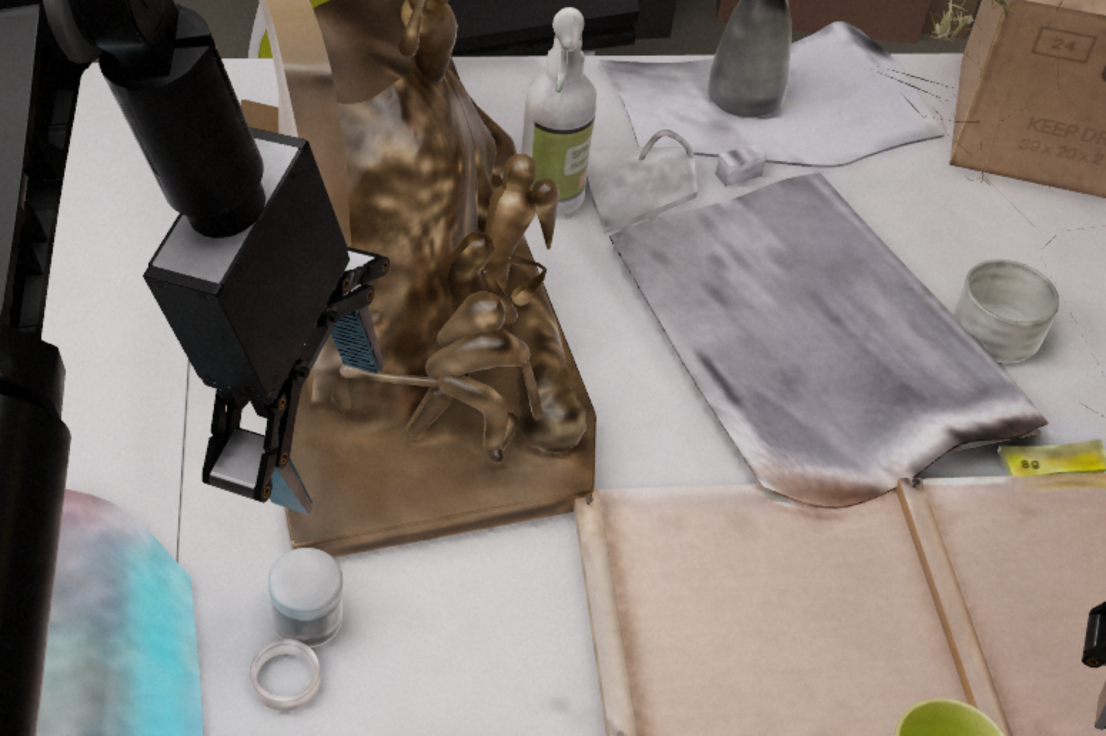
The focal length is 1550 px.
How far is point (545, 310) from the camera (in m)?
1.414
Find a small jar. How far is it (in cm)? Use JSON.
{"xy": [294, 612], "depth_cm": 117.6}
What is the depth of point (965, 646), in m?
1.194
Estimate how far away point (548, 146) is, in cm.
150.2
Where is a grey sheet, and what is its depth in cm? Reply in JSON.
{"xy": [871, 374], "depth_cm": 139.3}
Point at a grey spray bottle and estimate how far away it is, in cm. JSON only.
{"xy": [757, 33], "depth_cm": 160.9}
